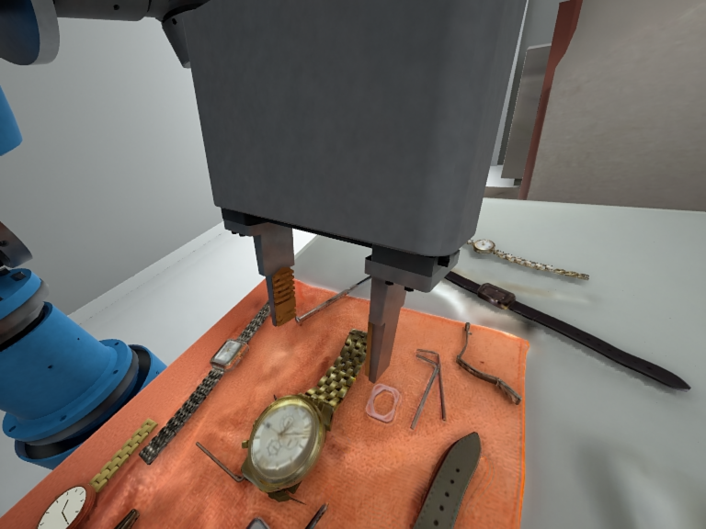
Looking at this photo, what's the depth of the surface at (2, 321)? In centimetres, please. 25.0 cm.
Depth difference? the gold chain watch at (477, 248) vs. the dark strap watch at (651, 369). In centimetres, please. 11.9 cm.
Give me the depth of the big gold watch at (272, 467). In centimetres, please. 14.1 cm.
Checking: how far is the leather strap watch at (459, 463) from my camera right now? In centimetres, please. 14.3 cm.
Range to the silver watch at (223, 356)? In centimetres, please. 22.1 cm.
distance camera the thin bent strip at (470, 369)
In centimetres, please. 18.2 cm.
